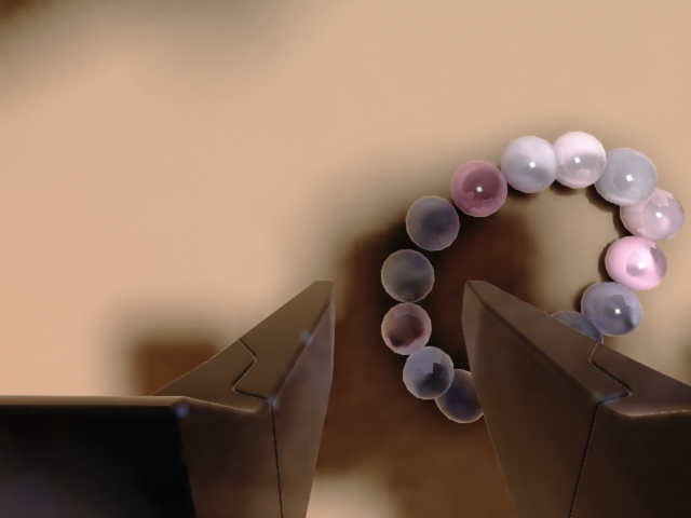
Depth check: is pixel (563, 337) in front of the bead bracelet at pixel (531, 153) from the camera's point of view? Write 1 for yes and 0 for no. 1
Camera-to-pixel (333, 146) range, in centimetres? Depth: 13.0 cm.
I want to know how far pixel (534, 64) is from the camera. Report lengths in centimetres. Approximately 12.4 cm.
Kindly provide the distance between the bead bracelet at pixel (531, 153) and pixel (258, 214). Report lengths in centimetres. They're about 7.0 cm apart.
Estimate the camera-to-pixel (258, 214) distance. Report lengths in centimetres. I'd estimate 13.5 cm.
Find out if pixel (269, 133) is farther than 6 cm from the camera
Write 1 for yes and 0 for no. 1
